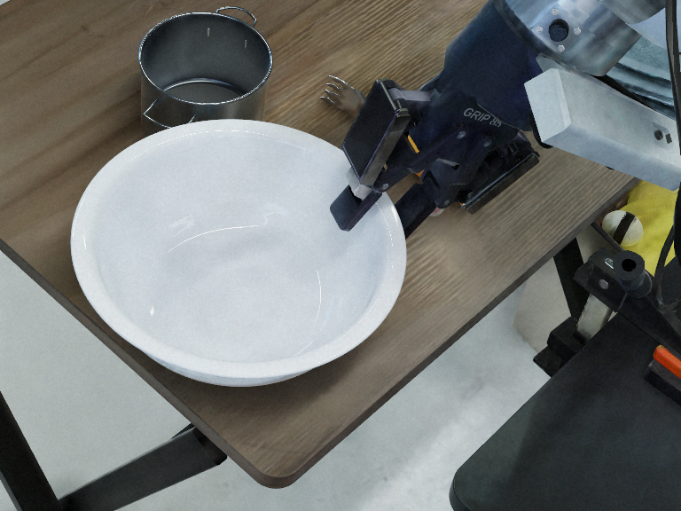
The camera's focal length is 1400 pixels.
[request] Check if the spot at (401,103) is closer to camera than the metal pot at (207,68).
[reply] yes
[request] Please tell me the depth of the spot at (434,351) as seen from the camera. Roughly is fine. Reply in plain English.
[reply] It's about 36 inches away.
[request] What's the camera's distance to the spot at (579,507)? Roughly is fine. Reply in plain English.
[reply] Depth: 33 inches.
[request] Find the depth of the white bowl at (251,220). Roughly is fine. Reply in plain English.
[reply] Around 38 inches.
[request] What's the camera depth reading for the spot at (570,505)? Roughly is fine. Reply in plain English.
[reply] 33 inches or so.
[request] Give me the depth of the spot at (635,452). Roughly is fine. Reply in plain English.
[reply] I'd estimate 34 inches.
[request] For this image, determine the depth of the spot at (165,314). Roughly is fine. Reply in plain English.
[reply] Depth: 36 inches.
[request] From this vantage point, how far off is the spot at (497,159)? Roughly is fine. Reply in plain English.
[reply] I'd estimate 36 inches.
